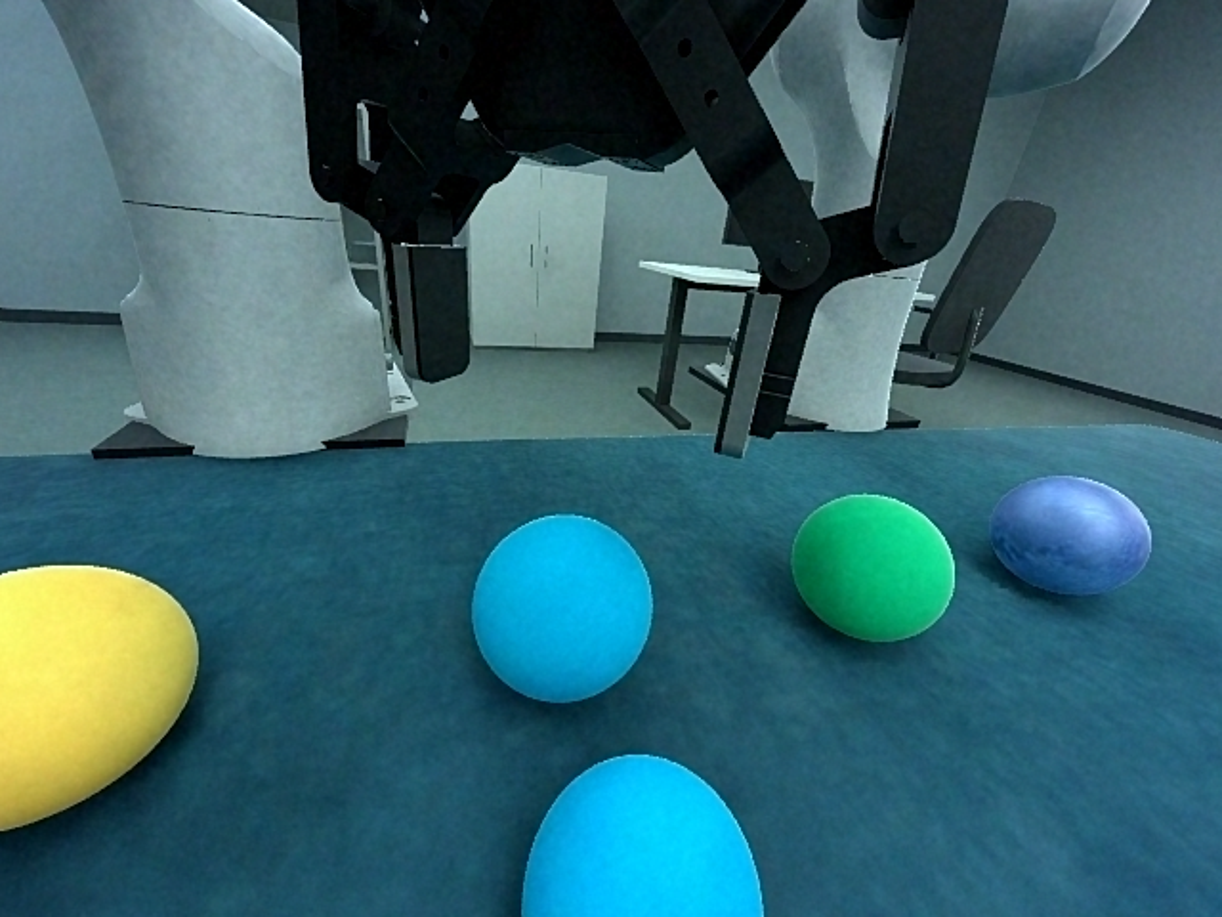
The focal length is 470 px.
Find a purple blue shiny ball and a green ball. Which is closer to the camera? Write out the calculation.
Purple blue shiny ball: pixel (1114, 533), depth ≈ 22.5 cm
Green ball: pixel (865, 554), depth ≈ 18.6 cm
Compare the depths: 18.6 < 22.5
Closer to the camera: green ball
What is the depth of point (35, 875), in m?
0.11
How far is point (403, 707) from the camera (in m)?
0.16
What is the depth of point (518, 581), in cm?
14.5
